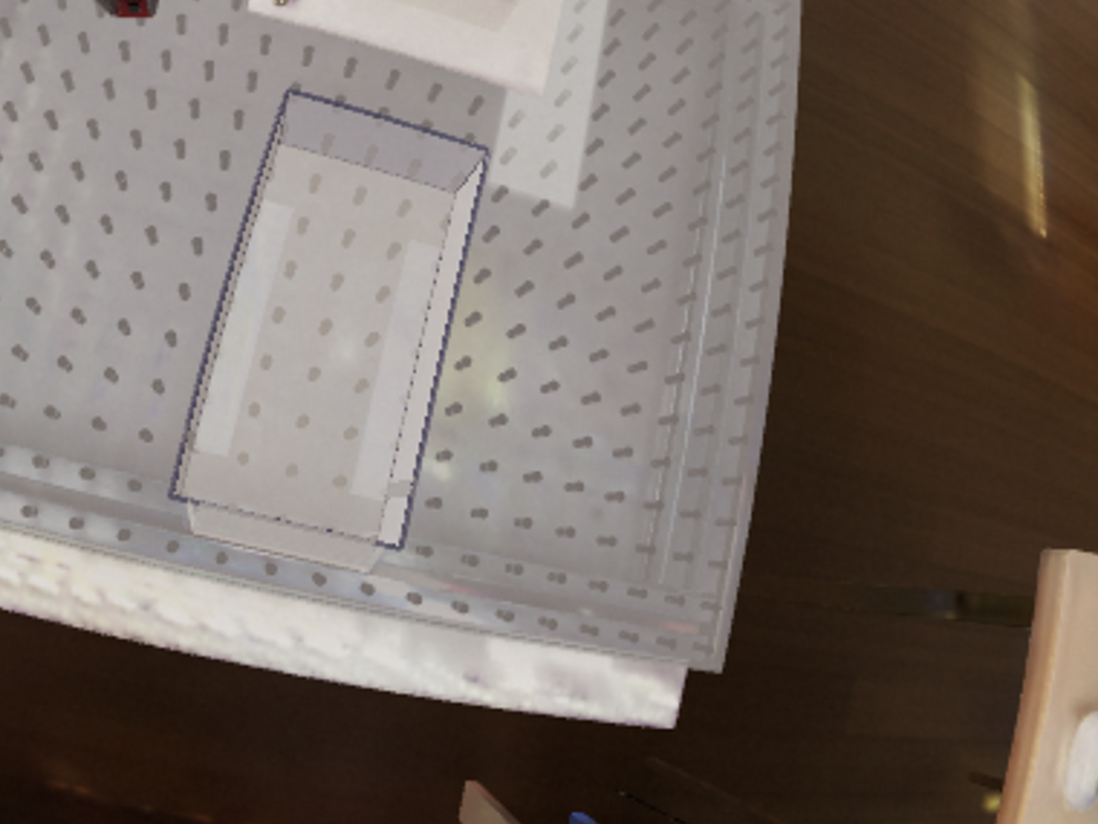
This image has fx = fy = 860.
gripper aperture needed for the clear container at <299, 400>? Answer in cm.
10.8
